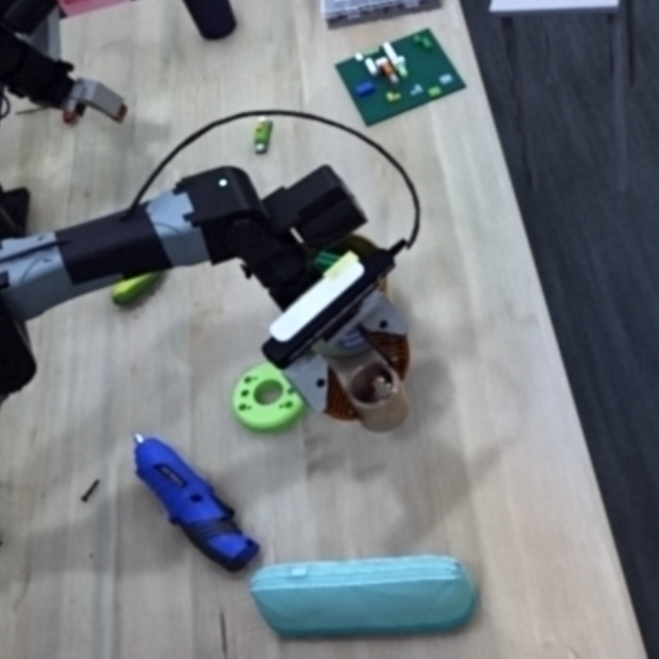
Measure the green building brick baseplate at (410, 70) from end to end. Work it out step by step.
Actual size ≈ 15.9 cm
Edges: (350, 95), (447, 56)
Apparent size = √((447 - 350)² + (95 - 56)²) = 105 px
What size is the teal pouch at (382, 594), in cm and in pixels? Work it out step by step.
Actual size ≈ 21.7 cm
Edges: (255, 600), (474, 591)
Apparent size = √((474 - 255)² + (600 - 591)²) = 219 px
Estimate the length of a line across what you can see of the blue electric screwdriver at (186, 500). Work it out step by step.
Actual size ≈ 5.7 cm
Edges: (168, 520), (206, 481)
Apparent size = √((206 - 168)² + (520 - 481)²) = 54 px
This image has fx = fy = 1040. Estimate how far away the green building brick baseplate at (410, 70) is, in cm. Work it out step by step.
Distance from the camera = focal length · actual size / apparent size = 1040 · 15.9 / 105 = 157.5 cm
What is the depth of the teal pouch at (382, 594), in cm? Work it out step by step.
Distance from the camera = focal length · actual size / apparent size = 1040 · 21.7 / 219 = 103.1 cm
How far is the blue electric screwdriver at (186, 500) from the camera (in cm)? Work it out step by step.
Distance from the camera = focal length · actual size / apparent size = 1040 · 5.7 / 54 = 109.8 cm
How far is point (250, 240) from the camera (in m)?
0.970
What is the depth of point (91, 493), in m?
1.215
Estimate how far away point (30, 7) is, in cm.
128.1
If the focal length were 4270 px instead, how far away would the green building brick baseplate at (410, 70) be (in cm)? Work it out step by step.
Distance from the camera = focal length · actual size / apparent size = 4270 · 15.9 / 105 = 646.6 cm
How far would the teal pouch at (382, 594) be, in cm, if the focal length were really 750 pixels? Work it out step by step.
Distance from the camera = focal length · actual size / apparent size = 750 · 21.7 / 219 = 74.3 cm
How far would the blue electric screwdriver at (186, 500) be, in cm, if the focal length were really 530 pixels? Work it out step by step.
Distance from the camera = focal length · actual size / apparent size = 530 · 5.7 / 54 = 55.9 cm
